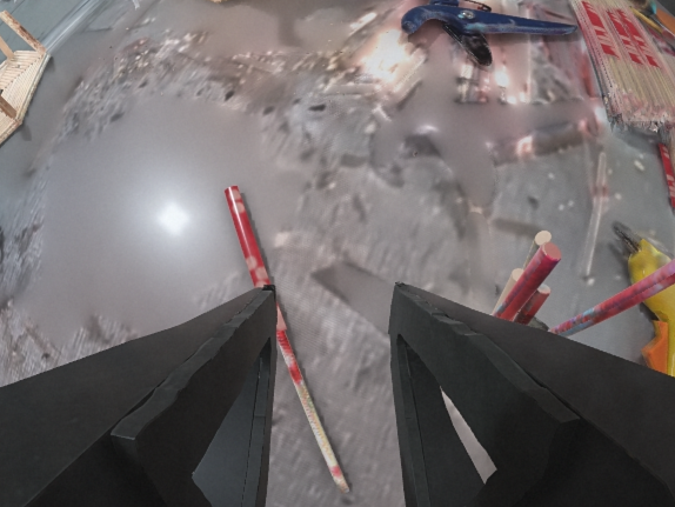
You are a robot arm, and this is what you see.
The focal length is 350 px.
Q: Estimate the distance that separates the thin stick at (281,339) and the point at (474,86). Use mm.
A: around 210mm
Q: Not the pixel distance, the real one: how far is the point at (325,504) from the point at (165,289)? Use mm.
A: around 142mm
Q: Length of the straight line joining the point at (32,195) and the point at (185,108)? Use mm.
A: around 145mm
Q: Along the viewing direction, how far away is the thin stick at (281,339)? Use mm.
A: around 163mm
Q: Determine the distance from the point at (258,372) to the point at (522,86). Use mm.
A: around 264mm
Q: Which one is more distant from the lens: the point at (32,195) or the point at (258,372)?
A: the point at (32,195)
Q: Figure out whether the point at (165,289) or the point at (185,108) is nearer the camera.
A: the point at (165,289)
